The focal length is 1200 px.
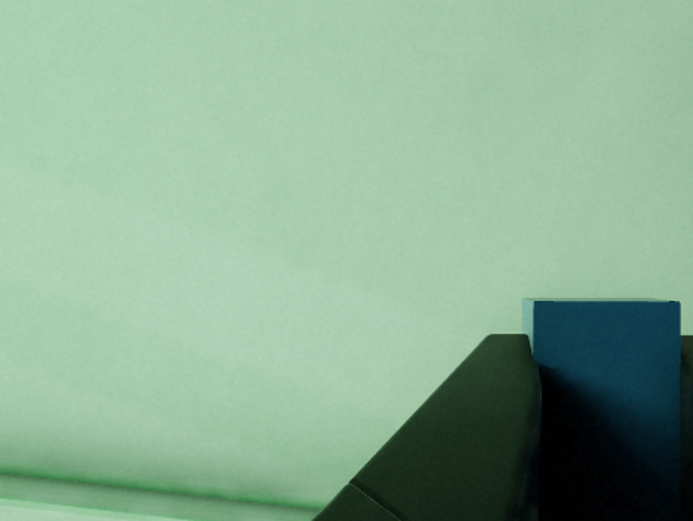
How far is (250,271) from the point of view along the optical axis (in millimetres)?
156

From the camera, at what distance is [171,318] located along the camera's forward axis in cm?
15.7

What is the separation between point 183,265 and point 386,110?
0.033 metres

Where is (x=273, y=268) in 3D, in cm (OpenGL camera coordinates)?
(-0.9, -0.1, -15.6)

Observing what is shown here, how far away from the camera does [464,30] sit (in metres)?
0.153

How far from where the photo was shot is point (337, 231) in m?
0.155

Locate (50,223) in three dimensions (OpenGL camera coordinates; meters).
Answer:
(-0.038, 0.005, -0.159)

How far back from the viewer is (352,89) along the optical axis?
0.508 ft

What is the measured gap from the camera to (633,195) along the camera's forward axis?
151 millimetres

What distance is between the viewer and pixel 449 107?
15.4cm

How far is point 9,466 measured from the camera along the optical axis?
15.9 centimetres

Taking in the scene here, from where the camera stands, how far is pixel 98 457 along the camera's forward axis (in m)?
0.158

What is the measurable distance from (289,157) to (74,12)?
3.4cm

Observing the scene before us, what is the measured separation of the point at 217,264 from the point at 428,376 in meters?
0.031

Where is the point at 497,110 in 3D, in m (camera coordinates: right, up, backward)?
(0.019, 0.019, -0.153)
